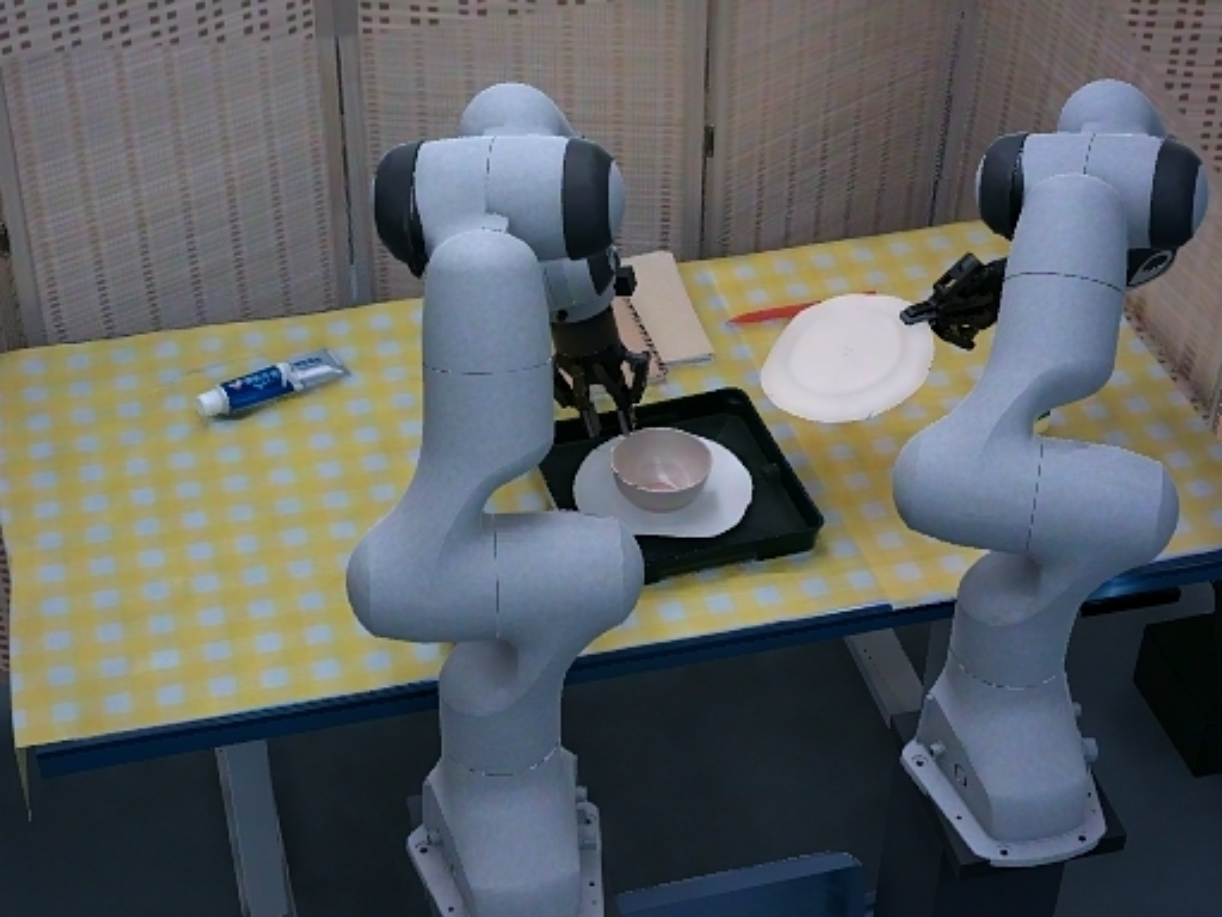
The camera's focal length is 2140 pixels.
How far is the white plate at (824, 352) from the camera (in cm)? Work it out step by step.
Actual size ≈ 19.5 cm
Edge pixels: (766, 358), (933, 358)
Size in pixels = 933 − 766 = 167 px
Depth = focal length × actual size ÷ size in pixels = 2140 × 19.5 ÷ 167 = 249.9 cm
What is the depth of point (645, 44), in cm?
278.6
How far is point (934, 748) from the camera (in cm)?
210.4
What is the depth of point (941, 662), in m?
2.95
